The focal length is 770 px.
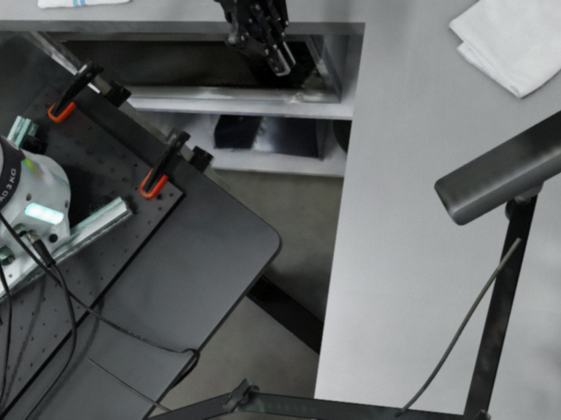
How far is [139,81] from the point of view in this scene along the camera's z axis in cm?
159.6

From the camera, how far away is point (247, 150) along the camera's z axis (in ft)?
6.57

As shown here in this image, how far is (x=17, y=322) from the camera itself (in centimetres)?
108.6

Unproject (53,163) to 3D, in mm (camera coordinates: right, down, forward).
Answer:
(-321, -66, 1084)

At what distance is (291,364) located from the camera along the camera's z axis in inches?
77.15

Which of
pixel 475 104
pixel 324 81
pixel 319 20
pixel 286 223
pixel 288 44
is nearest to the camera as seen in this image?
pixel 475 104

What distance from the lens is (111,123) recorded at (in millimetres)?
1158

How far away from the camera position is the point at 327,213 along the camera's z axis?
2.05m

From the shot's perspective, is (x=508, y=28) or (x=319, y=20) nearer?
(x=508, y=28)

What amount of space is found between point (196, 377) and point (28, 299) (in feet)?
3.22

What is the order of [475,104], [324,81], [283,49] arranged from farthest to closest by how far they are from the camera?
[324,81] → [475,104] → [283,49]

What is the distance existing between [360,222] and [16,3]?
0.73m

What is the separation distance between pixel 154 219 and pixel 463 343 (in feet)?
1.48

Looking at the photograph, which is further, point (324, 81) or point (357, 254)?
point (324, 81)

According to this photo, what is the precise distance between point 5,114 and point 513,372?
84.4 cm

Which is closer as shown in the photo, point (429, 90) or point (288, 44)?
point (429, 90)

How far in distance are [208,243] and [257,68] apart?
50.8 cm

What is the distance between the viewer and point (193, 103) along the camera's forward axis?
1.66 m

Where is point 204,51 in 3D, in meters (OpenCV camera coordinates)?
(-0.141, -0.293, 1.418)

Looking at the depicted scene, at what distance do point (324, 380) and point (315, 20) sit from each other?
53.2cm

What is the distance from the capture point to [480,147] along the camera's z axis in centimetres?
104.3

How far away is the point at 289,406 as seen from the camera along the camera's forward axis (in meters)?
0.81

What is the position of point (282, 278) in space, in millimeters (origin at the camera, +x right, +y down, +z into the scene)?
(5, 180, 2031)
